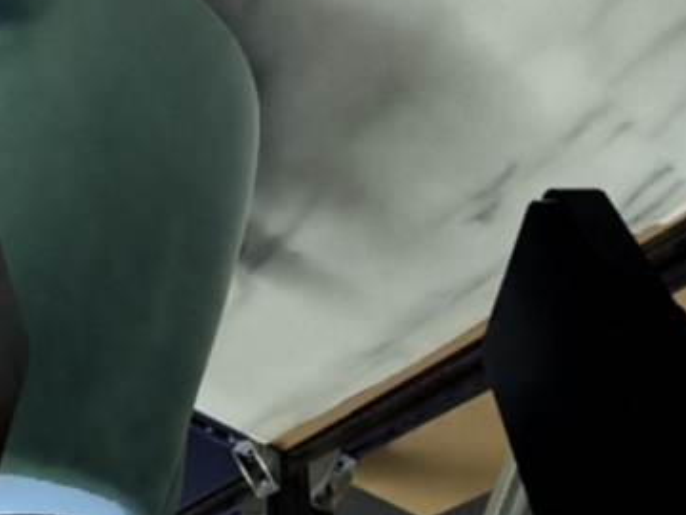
Prompt: From where this photo was taken, how far away is the spot at (54, 391)? No need to be exact.
Response: Roughly 14 centimetres

Prompt: Is the spot at (599, 52) less than 14 centimetres away from where the picture was taken? (yes/no)
Response: No

Prompt: When you look at this photo, can you tell me which of the two, the spot at (52, 376) or the spot at (578, 330), is positioned farther away from the camera that took it?
Response: The spot at (52, 376)

Prompt: Checking: how far is the spot at (507, 292) from my camera right now? No need to be exact.
Response: Roughly 9 centimetres

Prompt: Is the spot at (265, 50) less than 50 centimetres away from where the picture was taken? (yes/no)
Response: Yes

Prompt: Guess how far the spot at (225, 430) is from the lens. No need to be exact.
Response: Roughly 48 centimetres

